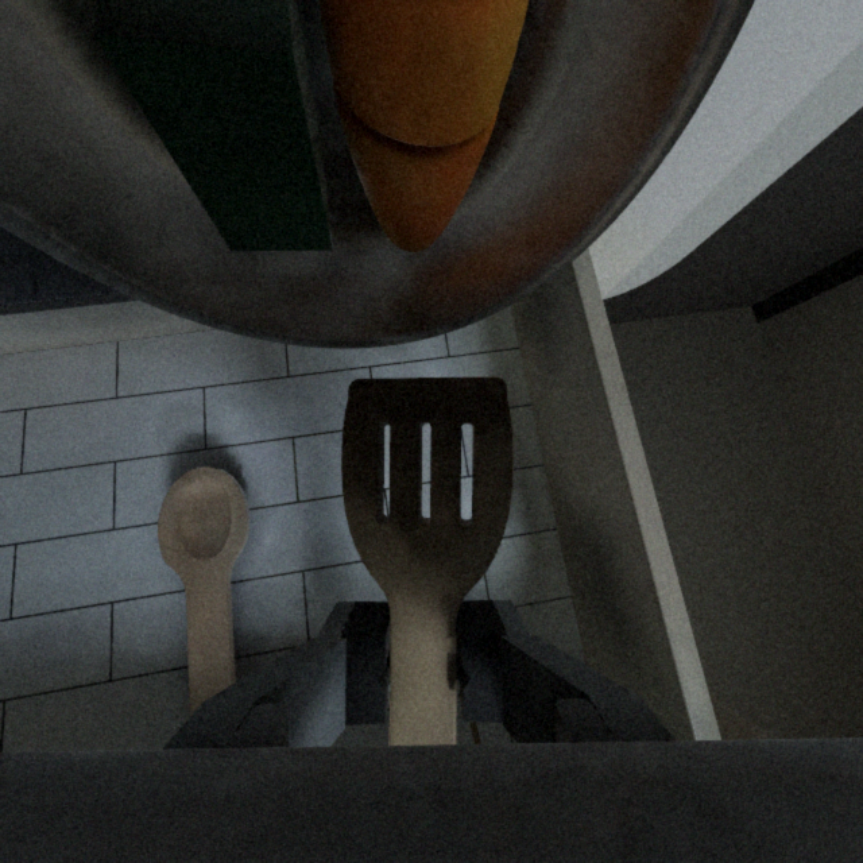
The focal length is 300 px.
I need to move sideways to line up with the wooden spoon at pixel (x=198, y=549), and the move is 0.107 metres left.
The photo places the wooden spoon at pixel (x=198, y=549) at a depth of 0.141 metres.
